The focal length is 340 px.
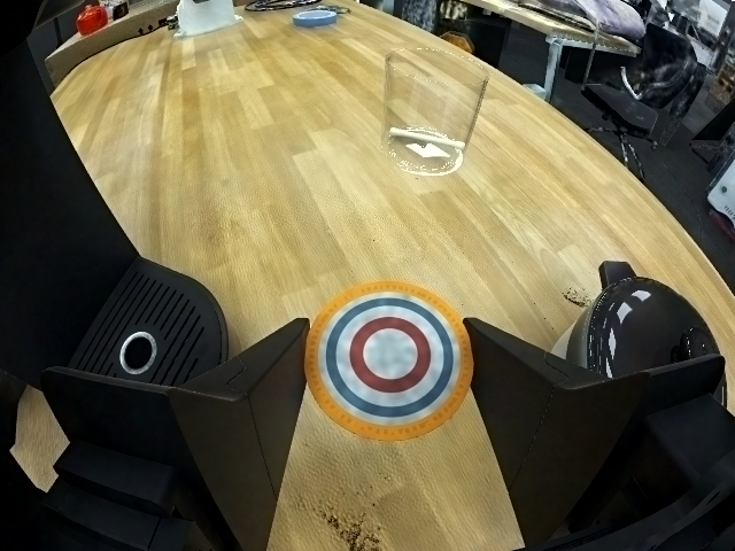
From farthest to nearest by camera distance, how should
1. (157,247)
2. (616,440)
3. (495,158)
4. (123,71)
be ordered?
(123,71) > (495,158) > (157,247) > (616,440)

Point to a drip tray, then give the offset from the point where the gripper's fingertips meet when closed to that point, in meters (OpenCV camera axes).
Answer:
[232,350], offset (-0.079, 0.022, 0.065)

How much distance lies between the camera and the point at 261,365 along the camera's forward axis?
70mm

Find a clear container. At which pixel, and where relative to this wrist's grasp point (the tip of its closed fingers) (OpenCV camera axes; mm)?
(441, 80), offset (68, -210, 182)

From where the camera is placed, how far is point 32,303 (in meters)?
0.12

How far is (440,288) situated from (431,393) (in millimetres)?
145

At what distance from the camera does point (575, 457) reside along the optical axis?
0.05 meters

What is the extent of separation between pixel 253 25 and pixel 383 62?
42.7 cm

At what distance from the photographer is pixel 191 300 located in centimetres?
18.2

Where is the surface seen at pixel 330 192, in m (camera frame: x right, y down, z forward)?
(-0.031, -0.070, 0.281)

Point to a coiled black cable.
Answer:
(263, 7)

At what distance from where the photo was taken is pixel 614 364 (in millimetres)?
125

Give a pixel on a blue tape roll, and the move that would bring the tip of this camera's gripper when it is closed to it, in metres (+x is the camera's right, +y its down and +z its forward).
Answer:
(299, 18), offset (-0.153, -0.577, 0.476)

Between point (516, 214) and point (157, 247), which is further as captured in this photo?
point (516, 214)

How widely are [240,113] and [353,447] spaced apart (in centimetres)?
37.8

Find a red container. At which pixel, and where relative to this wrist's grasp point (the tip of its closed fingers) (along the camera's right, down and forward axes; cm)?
(99,18), offset (-90.0, -87.6, 54.1)

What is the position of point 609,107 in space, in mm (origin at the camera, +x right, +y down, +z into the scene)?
(1148, -799, 1198)

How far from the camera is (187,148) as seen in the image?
1.054ft

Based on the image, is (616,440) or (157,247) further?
(157,247)

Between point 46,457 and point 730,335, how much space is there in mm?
614

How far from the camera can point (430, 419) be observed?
8.7 centimetres

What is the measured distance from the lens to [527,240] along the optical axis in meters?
0.26
